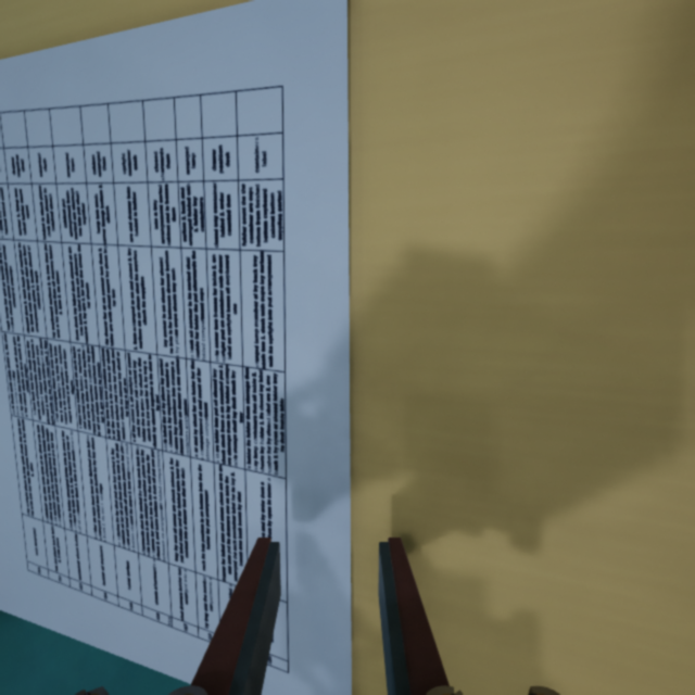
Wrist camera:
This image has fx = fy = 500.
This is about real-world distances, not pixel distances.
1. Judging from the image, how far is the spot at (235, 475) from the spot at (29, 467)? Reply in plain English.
They're about 4.9 in apart.
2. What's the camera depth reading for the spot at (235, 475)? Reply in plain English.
Looks like 8.0 in.
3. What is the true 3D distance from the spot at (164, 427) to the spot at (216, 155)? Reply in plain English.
I'd say 4.4 in.
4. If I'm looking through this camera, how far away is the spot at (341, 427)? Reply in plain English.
Somewhere near 7.2 in.
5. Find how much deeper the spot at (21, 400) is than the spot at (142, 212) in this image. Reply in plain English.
That's about 1.9 in.
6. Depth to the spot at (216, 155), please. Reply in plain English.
Somewhere near 7.2 in.
